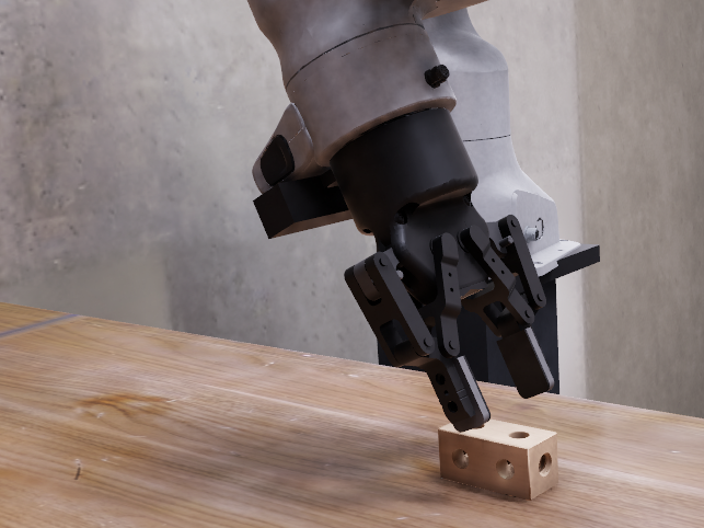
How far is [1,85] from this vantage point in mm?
1290

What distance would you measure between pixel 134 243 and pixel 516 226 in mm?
878

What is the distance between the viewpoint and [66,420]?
0.783 m

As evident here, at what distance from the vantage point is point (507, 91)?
111.2 centimetres

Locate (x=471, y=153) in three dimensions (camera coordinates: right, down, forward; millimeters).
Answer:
(119, -110, 1091)

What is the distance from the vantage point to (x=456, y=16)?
113.6 cm

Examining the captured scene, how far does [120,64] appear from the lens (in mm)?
1411

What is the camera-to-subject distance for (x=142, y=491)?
64.0cm

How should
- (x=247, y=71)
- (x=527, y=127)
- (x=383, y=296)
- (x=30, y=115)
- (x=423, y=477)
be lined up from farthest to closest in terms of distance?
1. (x=527, y=127)
2. (x=247, y=71)
3. (x=30, y=115)
4. (x=423, y=477)
5. (x=383, y=296)

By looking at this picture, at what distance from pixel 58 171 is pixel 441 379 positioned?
0.890 meters

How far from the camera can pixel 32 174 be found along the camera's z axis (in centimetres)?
132.7

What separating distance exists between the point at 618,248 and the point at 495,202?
136.1 cm

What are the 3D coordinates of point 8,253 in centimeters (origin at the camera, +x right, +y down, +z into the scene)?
(-41.3, -1.3, 131.0)

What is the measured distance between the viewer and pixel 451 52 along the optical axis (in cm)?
108.1

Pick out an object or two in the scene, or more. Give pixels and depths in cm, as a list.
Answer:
- wooden block [522, 466]: 58.6 cm

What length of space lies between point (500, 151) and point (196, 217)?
21.82 inches

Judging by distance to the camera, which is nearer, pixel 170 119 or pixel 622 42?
pixel 170 119

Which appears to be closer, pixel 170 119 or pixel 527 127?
pixel 170 119
